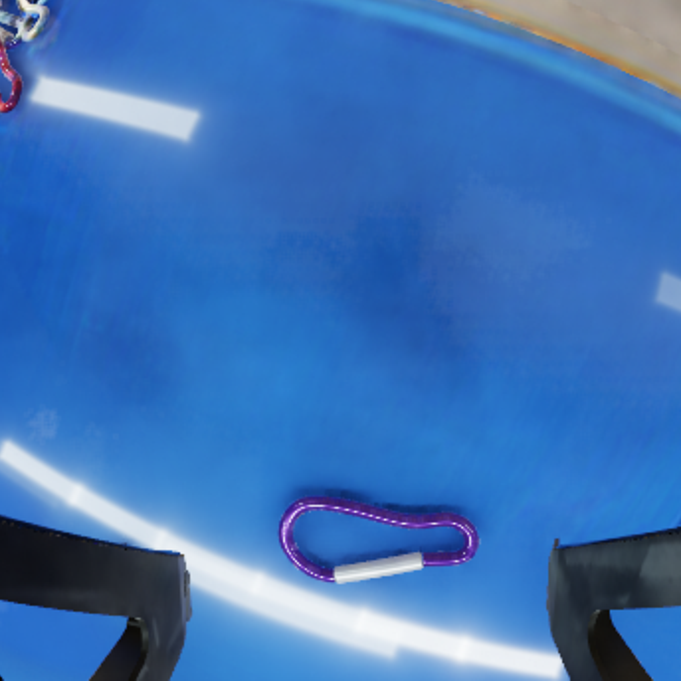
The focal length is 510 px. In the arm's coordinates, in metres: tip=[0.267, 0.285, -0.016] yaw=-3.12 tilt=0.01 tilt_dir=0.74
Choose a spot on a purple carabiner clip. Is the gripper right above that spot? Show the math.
Purple carabiner clip: at (434, 519)
Spot straight below the gripper: (373, 530)
Error right in the image ≈ 0.014 m
Error up in the image ≈ 0.004 m
Image right, in the arm's axes = (cos(yaw), sin(yaw)) = (cos(-3.12), sin(-3.12)) = (-1.000, -0.022)
Image up, in the arm's axes = (-sin(yaw), cos(yaw)) = (0.022, -1.000)
Move = error right × image right + error up × image up = 0.014 × (-1.000, -0.022) + 0.004 × (0.022, -1.000) = (-0.014, -0.004) m
Target = tip + move = (0.267, 0.285) + (-0.014, -0.004) = (0.253, 0.281) m
Distance to move = √((-0.014)² + (-0.004)²) = 0.015 m
Lined up (within 0.02 m)? 0.015 < 0.02, so yes
